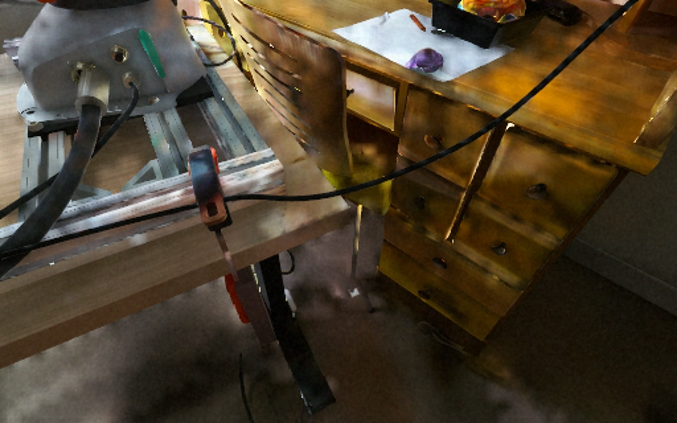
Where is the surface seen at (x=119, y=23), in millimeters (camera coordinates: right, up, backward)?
(-235, 202, -369)

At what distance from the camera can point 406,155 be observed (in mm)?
710

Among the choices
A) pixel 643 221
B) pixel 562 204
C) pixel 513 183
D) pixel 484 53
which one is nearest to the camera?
pixel 562 204

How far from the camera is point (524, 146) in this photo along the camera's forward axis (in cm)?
52.9

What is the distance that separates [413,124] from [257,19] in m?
0.344

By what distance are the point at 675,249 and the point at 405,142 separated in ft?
3.107

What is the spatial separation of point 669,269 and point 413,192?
0.922 metres

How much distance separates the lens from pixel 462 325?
3.117ft

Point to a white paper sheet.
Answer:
[380, 38]

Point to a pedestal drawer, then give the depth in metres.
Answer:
[464,271], 0.785 metres

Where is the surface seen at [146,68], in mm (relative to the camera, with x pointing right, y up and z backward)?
(-225, 168, -402)

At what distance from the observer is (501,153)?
561 millimetres

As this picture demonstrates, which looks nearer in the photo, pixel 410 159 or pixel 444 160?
pixel 444 160

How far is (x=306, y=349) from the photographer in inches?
36.05

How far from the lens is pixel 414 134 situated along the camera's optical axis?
669mm

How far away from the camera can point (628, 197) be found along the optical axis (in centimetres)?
102.1

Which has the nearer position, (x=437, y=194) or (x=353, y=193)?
(x=437, y=194)

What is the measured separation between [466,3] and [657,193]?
2.635 feet

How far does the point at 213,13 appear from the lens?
93.5 centimetres
